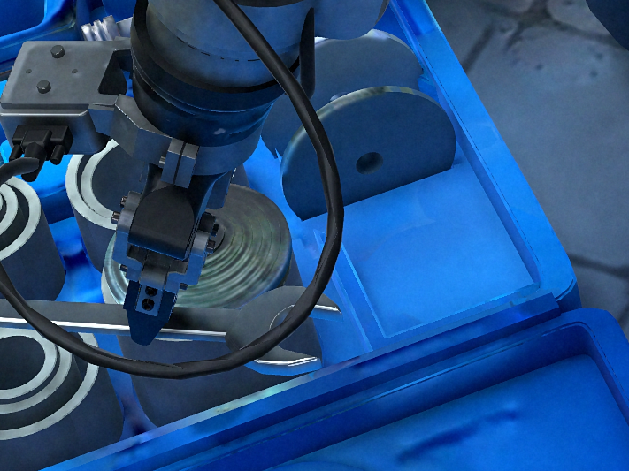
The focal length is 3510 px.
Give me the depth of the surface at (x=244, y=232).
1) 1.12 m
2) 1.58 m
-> 2
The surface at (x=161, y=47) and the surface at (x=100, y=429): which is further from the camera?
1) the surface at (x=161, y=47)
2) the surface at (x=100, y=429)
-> 2
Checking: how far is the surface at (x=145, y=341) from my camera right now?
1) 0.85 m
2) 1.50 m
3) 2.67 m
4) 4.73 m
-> 2
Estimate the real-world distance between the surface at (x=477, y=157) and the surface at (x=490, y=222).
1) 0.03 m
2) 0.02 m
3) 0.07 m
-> 1
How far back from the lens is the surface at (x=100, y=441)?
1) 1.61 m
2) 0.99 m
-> 1
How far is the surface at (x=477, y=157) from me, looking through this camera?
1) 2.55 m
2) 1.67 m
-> 2
